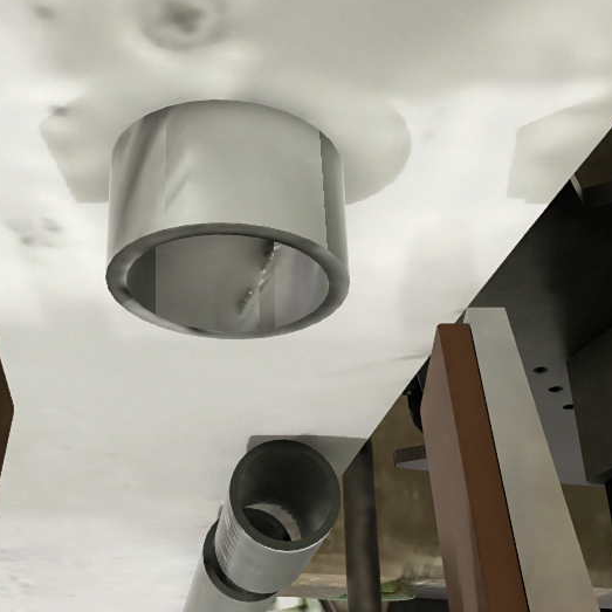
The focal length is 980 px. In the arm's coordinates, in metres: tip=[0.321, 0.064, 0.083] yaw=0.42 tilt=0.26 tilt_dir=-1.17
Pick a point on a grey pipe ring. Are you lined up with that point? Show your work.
Grey pipe ring: pixel (274, 247)
Spot straight below the gripper: (220, 176)
Offset right in the picture ≈ 0.007 m
Offset up in the picture ≈ -0.007 m
Picture right, in the arm's axes = (cos(yaw), sin(yaw)) = (cos(0.42), sin(0.42)) = (0.913, 0.408)
Picture up, in the arm's axes = (-sin(yaw), cos(yaw)) = (-0.408, 0.913)
Move = offset right * picture right + offset up * picture up = 0.007 * (0.913, 0.408) + (-0.007) * (-0.408, 0.913) = (0.009, -0.004) m
New position = tip + move = (0.321, 0.064) + (0.009, -0.004) = (0.330, 0.060) m
Distance to move = sqrt(0.009^2 + (-0.004)^2) = 0.010 m
Lined up (within 0.02 m)? 0.010 < 0.02, so yes
